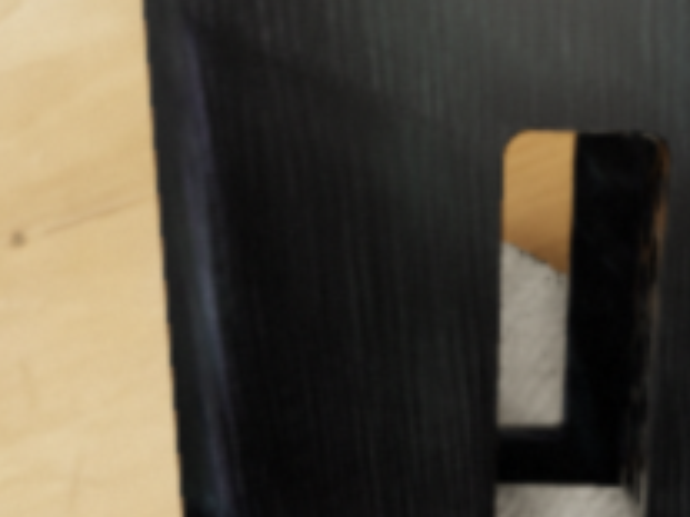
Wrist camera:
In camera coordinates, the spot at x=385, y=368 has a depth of 0.10 m.
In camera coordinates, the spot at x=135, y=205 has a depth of 0.32 m.
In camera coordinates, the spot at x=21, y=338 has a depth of 0.30 m.
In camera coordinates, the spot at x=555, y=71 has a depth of 0.09 m.
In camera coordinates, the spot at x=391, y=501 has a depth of 0.10 m.
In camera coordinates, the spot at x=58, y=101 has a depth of 0.35 m.
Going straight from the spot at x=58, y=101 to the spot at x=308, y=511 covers 0.28 m.
